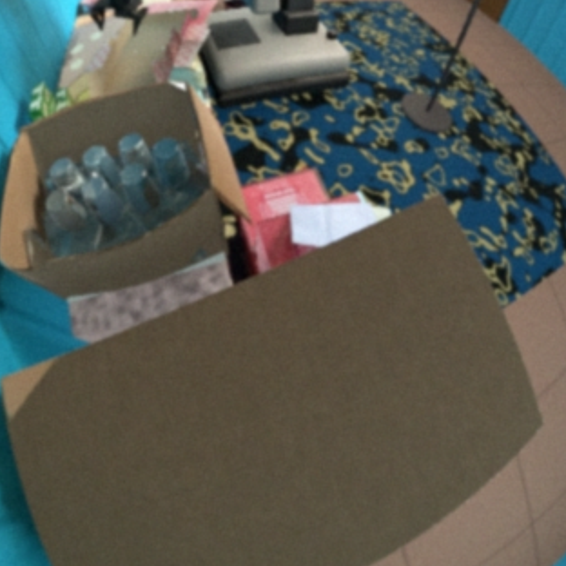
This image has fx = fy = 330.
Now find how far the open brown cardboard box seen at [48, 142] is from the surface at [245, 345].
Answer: Estimated: 53.8 cm.
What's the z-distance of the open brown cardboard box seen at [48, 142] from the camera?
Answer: That's 46.6 cm.
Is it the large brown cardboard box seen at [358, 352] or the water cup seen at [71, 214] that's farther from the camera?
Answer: The more distant is the water cup.
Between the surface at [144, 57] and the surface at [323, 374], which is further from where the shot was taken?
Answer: That's the surface at [144, 57].
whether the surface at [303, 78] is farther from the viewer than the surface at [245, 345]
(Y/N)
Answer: Y
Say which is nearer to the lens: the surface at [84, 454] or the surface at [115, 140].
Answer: The surface at [84, 454] is closest.
